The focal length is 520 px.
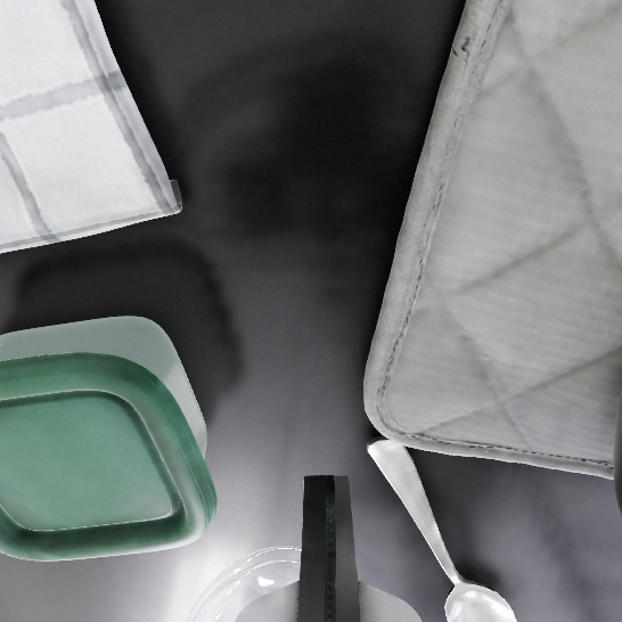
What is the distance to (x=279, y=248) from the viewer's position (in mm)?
170

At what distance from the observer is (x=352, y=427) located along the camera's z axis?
0.711 feet

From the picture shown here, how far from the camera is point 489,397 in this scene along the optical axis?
19.4 centimetres

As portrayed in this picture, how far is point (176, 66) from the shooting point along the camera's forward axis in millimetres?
138

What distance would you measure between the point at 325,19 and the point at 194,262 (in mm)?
85

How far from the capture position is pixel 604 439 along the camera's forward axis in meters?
0.20

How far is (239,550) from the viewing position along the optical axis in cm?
26.7

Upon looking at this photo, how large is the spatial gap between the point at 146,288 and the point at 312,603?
0.12m

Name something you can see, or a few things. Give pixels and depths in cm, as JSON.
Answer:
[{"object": "silver spoon", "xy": [468, 608], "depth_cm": 28.9}]

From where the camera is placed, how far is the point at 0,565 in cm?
27.7

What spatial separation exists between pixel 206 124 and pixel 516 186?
0.09 m

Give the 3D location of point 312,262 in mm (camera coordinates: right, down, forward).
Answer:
(1, -17, 173)

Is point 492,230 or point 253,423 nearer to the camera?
point 492,230

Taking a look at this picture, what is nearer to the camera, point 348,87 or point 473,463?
point 348,87

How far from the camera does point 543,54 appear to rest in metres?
0.13

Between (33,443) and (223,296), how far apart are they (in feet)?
0.25

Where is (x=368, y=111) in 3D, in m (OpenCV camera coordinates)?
(0.016, -0.057, 0.144)

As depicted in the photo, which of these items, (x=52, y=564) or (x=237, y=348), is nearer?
(x=237, y=348)
